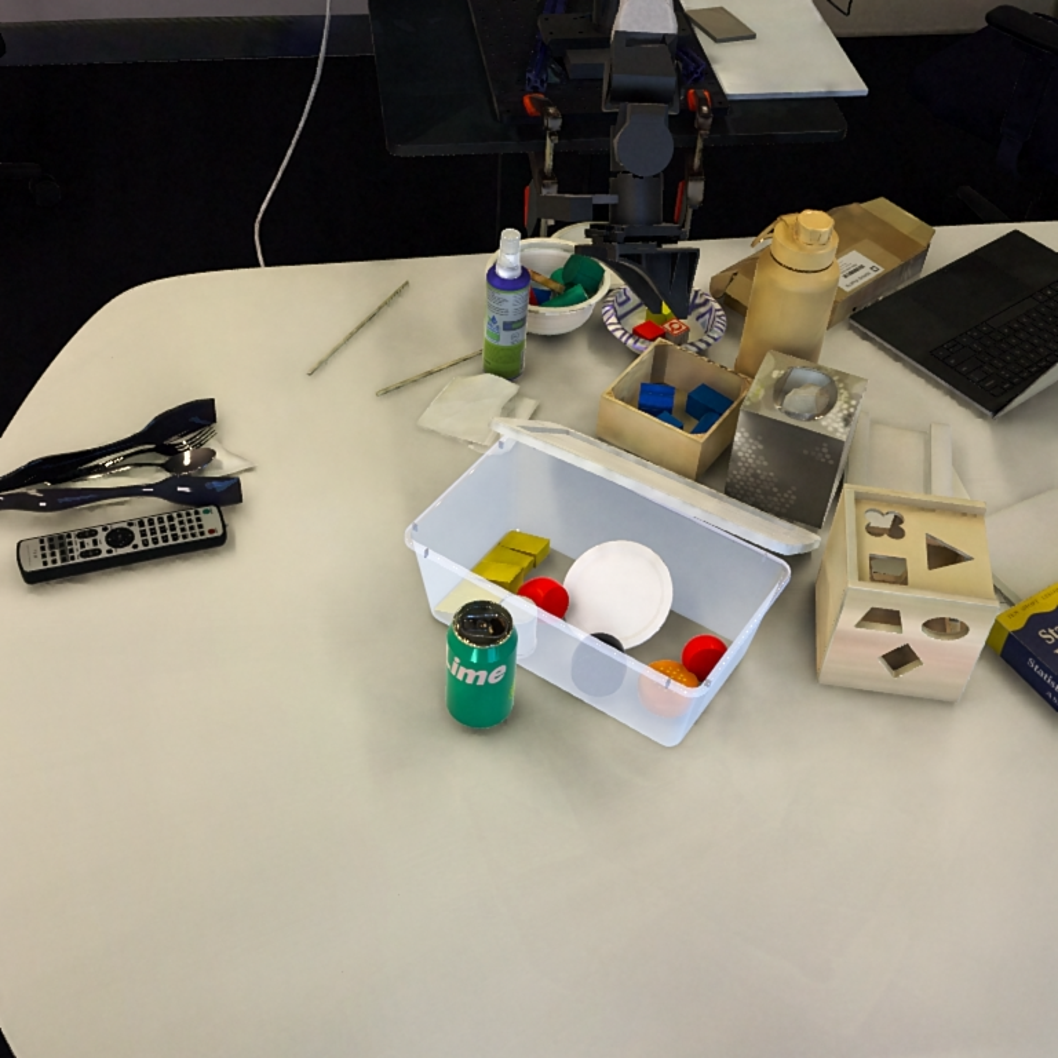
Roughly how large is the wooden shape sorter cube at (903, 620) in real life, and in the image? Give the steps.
Actual size ≈ 19.6 cm
Opposite edges: (894, 694), (921, 493)
Size in pixels = √((921 - 894)² + (694 - 493)²) = 203 px
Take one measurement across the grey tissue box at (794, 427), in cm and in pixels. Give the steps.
Actual size ≈ 16.6 cm
Opposite edges: (770, 512), (814, 363)
Size in pixels = √((814 - 770)² + (512 - 363)²) = 155 px
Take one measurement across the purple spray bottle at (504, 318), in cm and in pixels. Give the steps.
Actual size ≈ 4.9 cm
Opposite edges: (485, 317), (527, 320)
Size in pixels = √((527 - 485)² + (320 - 317)²) = 42 px
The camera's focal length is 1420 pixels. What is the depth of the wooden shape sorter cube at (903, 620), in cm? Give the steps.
Depth = focal length × actual size / size in pixels = 1420 × 19.6 / 203 = 137.1 cm
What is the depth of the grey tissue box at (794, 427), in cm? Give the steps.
Depth = focal length × actual size / size in pixels = 1420 × 16.6 / 155 = 152.1 cm
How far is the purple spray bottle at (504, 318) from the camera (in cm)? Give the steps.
Depth = focal length × actual size / size in pixels = 1420 × 4.9 / 42 = 165.7 cm
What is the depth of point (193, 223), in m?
3.17
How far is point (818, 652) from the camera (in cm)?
139.7
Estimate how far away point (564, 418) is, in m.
1.64
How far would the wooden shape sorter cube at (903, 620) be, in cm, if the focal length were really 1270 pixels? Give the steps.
Depth = focal length × actual size / size in pixels = 1270 × 19.6 / 203 = 122.6 cm
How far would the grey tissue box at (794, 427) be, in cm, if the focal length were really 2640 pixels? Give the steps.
Depth = focal length × actual size / size in pixels = 2640 × 16.6 / 155 = 282.7 cm
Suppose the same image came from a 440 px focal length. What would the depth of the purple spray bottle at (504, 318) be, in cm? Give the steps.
Depth = focal length × actual size / size in pixels = 440 × 4.9 / 42 = 51.3 cm
